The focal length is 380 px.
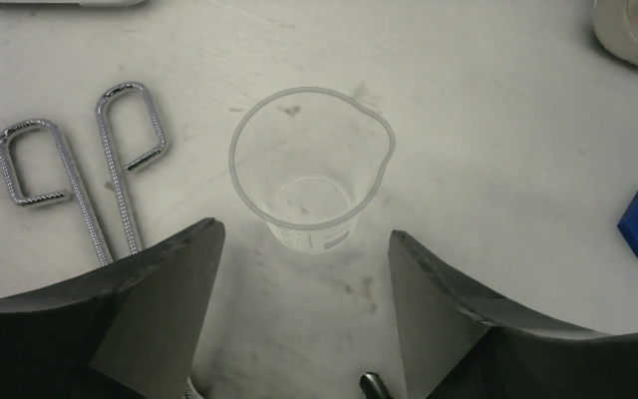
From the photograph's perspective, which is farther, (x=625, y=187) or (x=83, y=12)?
(x=83, y=12)

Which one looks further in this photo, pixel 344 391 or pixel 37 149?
pixel 37 149

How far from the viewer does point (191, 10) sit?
21.7 cm

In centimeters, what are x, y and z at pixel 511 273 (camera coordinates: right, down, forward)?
(8.4, 3.3, 16.7)

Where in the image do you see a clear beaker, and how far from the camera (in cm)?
(303, 171), 18.0 cm

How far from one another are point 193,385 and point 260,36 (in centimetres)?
17.5

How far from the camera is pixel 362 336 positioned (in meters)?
0.160

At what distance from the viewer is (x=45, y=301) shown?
7.0 centimetres

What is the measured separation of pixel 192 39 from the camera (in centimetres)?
21.0

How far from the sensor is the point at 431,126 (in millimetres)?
191

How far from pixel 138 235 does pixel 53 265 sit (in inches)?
1.58

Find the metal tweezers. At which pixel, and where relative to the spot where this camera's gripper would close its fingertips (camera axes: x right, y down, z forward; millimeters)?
(379, 390), offset (29, 67, 6)

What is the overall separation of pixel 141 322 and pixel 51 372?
25 mm

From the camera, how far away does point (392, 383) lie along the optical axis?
0.504ft

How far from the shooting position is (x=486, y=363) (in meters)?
0.072

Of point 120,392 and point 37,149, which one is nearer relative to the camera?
point 120,392

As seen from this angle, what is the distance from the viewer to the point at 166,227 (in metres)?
0.176

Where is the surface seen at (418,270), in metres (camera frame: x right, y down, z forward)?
(0.029, 0.021, 0.110)
